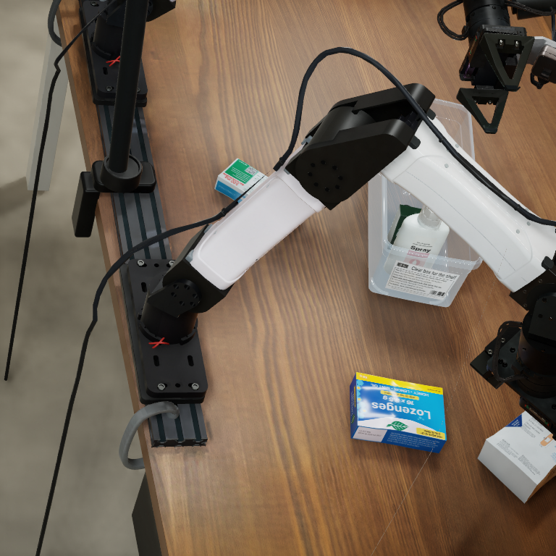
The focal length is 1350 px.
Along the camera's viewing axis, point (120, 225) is 1.69m out.
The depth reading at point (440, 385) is 1.66m.
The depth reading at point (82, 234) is 1.77m.
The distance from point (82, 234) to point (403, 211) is 0.42m.
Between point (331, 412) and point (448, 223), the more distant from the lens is point (331, 412).
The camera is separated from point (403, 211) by 1.76m.
